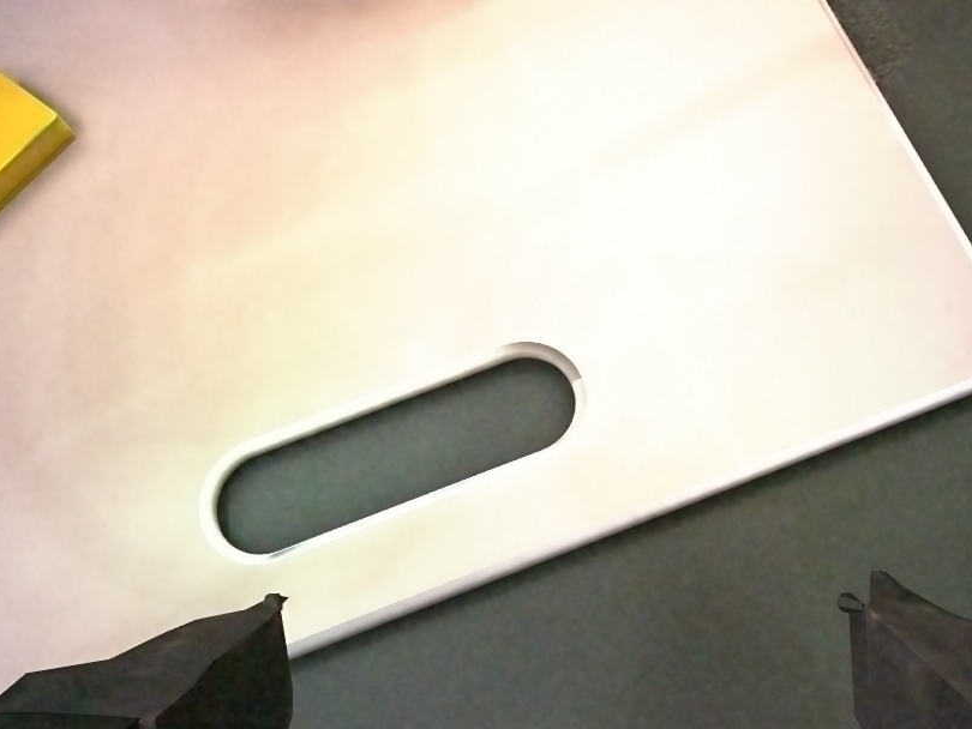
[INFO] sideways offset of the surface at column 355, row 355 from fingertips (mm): left 50
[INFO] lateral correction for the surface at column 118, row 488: left
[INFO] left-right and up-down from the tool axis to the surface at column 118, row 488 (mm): left 100; down 51
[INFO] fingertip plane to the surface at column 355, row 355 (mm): 134
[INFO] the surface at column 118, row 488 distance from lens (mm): 232
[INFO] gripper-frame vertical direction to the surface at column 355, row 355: down
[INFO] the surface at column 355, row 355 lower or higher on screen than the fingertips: higher
